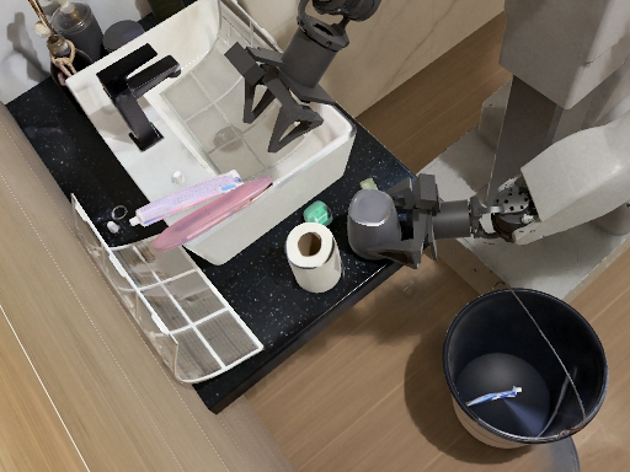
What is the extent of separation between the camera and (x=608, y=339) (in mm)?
1638

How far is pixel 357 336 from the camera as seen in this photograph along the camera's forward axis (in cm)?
174.1

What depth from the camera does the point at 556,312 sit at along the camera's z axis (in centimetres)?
136.9

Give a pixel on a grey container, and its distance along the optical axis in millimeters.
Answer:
(364, 216), 880 millimeters

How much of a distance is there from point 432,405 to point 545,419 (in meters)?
0.288

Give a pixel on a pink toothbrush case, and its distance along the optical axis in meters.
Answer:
(251,189), 0.870 meters

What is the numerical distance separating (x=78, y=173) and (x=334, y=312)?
1.833 ft

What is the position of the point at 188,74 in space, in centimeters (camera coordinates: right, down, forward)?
(-23.8, -30.5, 114.1)

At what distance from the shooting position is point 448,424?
1596 millimetres

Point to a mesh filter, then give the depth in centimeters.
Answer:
(172,287), 95.9 centimeters

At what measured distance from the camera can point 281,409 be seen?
5.497ft

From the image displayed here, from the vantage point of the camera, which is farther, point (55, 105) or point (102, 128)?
point (55, 105)

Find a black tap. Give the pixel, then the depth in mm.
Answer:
(142, 139), 941 mm

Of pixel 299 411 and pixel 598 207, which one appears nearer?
pixel 598 207

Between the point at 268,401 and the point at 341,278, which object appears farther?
the point at 268,401

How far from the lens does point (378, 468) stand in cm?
157.1

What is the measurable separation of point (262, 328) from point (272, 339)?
0.97 inches

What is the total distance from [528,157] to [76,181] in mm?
916

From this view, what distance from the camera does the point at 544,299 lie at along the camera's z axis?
1.354 metres

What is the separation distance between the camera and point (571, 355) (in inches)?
55.80

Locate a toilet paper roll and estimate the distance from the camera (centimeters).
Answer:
[310, 263], 87.2 centimeters

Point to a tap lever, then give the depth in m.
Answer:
(118, 76), 0.835 m

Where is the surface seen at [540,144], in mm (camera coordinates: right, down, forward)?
(458, -186, 1228)
